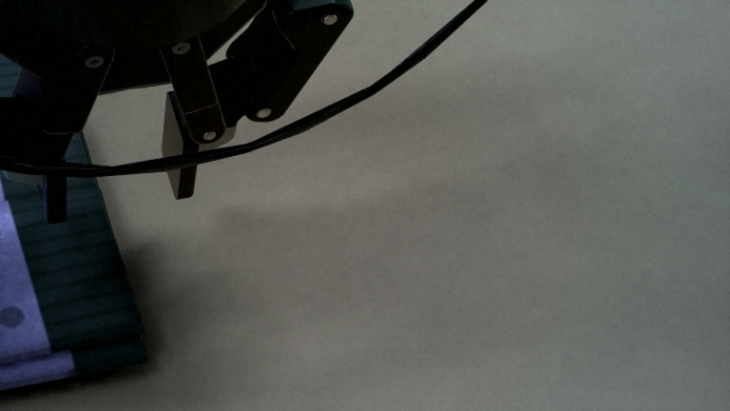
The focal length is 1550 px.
[request] how far away is the spot at pixel (639, 337) from the camera in this shot
[centimeters] Use a full sentence.
[reply] The distance from the camera to the spot at pixel (639, 337) is 56.3 centimeters.
[request] Tell me whether the spot at pixel (283, 20) is closer to the camera than the spot at pixel (717, 389).
[reply] Yes.
[request] Who is nearer to the camera, the spot at pixel (364, 242) or the spot at pixel (242, 0)? Use a full sentence.
[reply] Of the spot at pixel (364, 242) and the spot at pixel (242, 0), the camera is closer to the spot at pixel (242, 0).
[request] distance camera the spot at pixel (711, 283)
[centimeters] Use a full sentence.
[reply] The depth at the spot at pixel (711, 283) is 58.4 centimeters.
[request] How much distance lies between the spot at pixel (364, 242) and the spot at pixel (639, 337), point to point in centimeters? Use a full sentence.
[reply] The distance of the spot at pixel (364, 242) from the spot at pixel (639, 337) is about 10.6 centimeters.
[request] Tell me how far into the scene the spot at pixel (493, 354) sits, measured from the camera. [centimeters] Use a full sentence.
[reply] From where the picture was taken, the spot at pixel (493, 354) is about 55.0 centimeters away.
